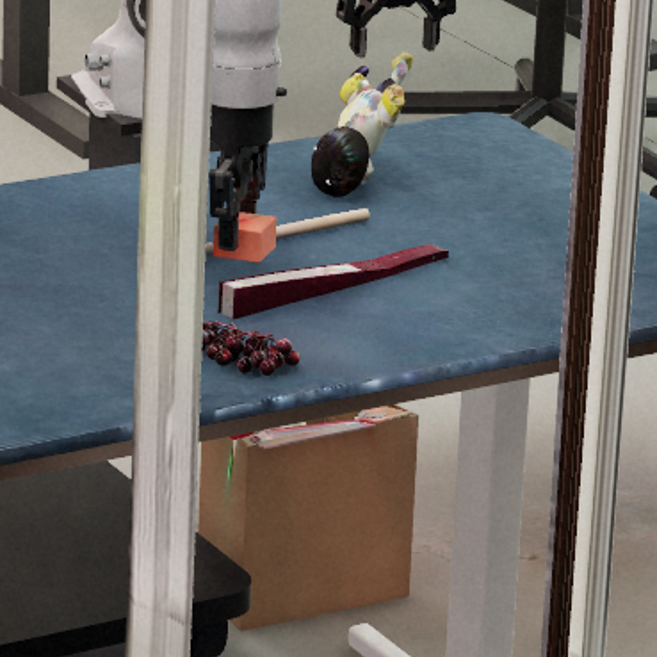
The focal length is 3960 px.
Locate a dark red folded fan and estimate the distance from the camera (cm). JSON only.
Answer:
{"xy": [294, 289], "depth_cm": 447.7}

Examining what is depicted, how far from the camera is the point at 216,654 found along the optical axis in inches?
203.19

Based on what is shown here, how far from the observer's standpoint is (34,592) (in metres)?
5.040

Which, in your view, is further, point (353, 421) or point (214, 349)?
point (353, 421)

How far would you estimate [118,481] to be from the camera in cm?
536.5

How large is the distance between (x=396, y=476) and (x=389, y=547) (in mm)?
104

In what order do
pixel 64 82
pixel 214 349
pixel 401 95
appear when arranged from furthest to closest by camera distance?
pixel 64 82 → pixel 401 95 → pixel 214 349

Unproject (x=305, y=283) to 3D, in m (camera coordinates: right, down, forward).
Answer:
(-0.026, -0.050, 4.485)

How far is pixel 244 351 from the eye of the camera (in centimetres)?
431.5

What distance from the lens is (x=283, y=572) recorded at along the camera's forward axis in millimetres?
5273

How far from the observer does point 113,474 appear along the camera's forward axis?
5.386 m

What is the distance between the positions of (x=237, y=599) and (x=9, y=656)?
325mm

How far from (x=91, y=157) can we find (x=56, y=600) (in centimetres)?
57.7

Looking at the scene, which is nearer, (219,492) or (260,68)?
(260,68)

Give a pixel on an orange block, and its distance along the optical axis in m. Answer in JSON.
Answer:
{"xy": [260, 239], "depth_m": 4.457}

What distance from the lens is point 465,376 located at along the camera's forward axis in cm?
436.2

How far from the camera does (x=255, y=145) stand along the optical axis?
442.4cm

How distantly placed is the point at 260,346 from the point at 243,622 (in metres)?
1.030

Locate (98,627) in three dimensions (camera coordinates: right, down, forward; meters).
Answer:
(-0.288, 0.375, 4.967)
